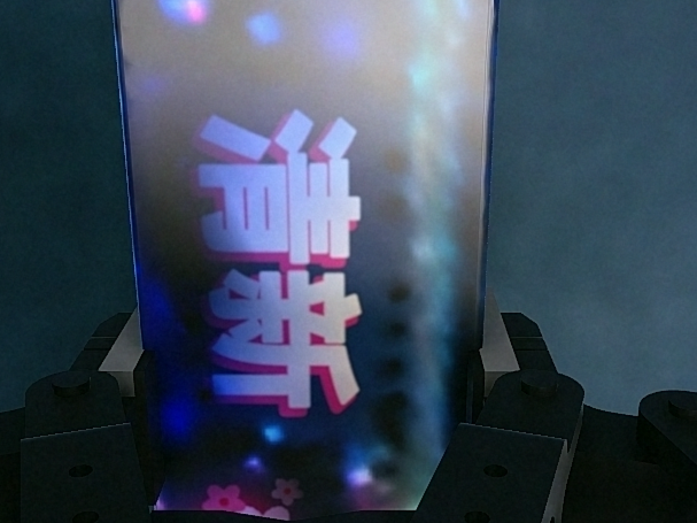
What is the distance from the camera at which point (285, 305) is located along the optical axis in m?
0.14

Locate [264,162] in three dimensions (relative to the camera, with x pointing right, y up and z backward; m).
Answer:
(-0.012, 0.014, -0.136)

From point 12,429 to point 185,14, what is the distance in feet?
0.20

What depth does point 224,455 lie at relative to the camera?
0.15 metres

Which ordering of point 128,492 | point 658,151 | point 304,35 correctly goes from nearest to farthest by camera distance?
point 128,492, point 304,35, point 658,151

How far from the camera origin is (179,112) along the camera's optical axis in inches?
5.29

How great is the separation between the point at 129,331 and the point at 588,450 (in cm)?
7.1

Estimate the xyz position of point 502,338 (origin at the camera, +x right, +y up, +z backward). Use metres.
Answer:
(0.023, -0.012, -0.149)

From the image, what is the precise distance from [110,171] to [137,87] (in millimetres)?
91

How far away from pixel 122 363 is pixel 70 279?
0.311ft

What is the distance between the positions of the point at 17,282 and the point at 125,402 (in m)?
0.10

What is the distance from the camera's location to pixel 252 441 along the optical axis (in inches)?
5.95

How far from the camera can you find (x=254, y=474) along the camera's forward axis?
0.15 meters

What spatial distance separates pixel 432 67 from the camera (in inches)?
5.18

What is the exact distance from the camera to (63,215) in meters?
0.23

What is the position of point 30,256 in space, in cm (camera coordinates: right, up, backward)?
(-7.3, 0.1, -22.9)

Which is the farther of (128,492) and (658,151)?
(658,151)

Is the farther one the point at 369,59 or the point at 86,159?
the point at 86,159

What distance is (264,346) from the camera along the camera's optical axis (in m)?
0.15

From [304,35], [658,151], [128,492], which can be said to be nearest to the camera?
[128,492]

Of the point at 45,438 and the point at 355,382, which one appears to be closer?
the point at 45,438

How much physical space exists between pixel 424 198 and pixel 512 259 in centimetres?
9.1

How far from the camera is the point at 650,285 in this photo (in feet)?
0.74
